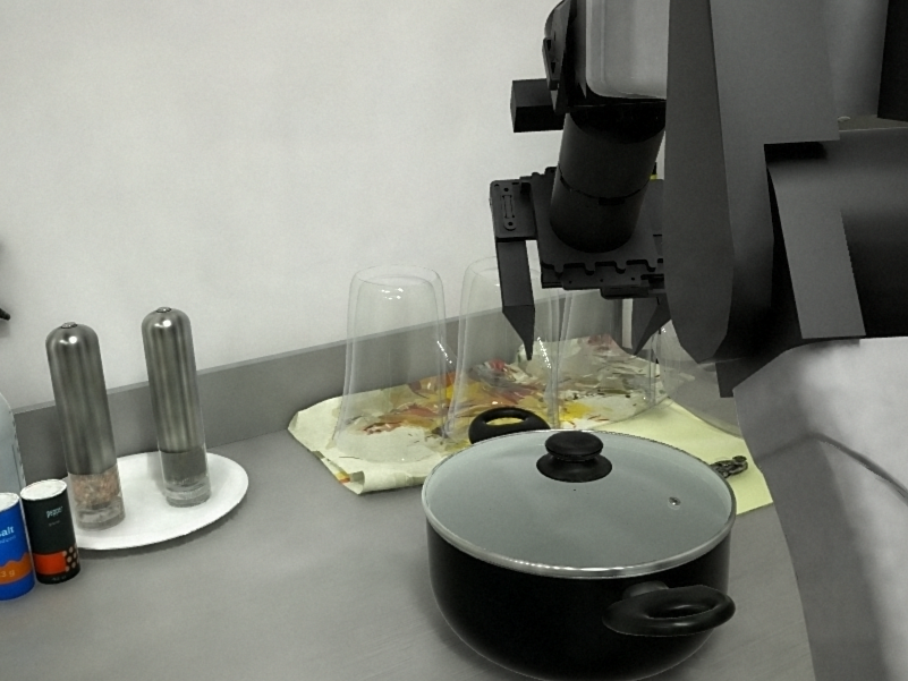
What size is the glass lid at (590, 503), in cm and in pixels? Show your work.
Physical size ≈ 24.1 cm
Edges: (421, 503), (736, 503)
Size in the image = 736 - 421 = 315 px
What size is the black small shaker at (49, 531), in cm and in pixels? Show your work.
Physical size ≈ 9.7 cm
Edges: (41, 481), (59, 583)
Size in the image = sqrt((59 - 41)^2 + (583 - 481)^2) = 104 px
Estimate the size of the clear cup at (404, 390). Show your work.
Physical size ≈ 22.8 cm
Edges: (397, 462), (419, 266)
Size in the image = sqrt((419 - 397)^2 + (462 - 266)^2) = 197 px
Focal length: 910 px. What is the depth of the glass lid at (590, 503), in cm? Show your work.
Depth = focal length * physical size / size in the image = 910 * 24.1 / 315 = 69.6 cm
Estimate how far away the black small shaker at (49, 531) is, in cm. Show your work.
Depth = focal length * physical size / size in the image = 910 * 9.7 / 104 = 84.9 cm
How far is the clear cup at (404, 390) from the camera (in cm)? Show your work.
Depth = focal length * physical size / size in the image = 910 * 22.8 / 197 = 105.3 cm
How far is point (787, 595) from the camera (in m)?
0.771
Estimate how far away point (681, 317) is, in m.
0.270
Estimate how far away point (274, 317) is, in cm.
116.4
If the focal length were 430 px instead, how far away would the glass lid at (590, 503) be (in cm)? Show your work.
Depth = focal length * physical size / size in the image = 430 * 24.1 / 315 = 32.9 cm
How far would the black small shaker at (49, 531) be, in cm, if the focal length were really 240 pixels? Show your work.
Depth = focal length * physical size / size in the image = 240 * 9.7 / 104 = 22.4 cm
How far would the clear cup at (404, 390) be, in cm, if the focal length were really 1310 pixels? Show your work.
Depth = focal length * physical size / size in the image = 1310 * 22.8 / 197 = 151.6 cm
